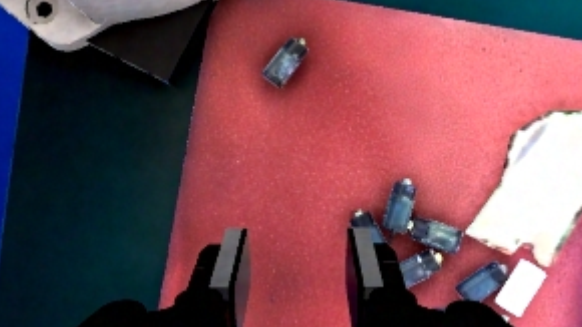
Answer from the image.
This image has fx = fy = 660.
(1) How far is the small dark block at (474,291) from where the picture was taken? (in inches)
Solution: 12.3 inches
(2) Say the depth of the surface at (422,23). (in inches)
Solution: 13.3 inches
(3) So is the surface at (239,161) further from the camera than 7 inches, would you say? Write 1 for yes and 0 for no.
Solution: 1
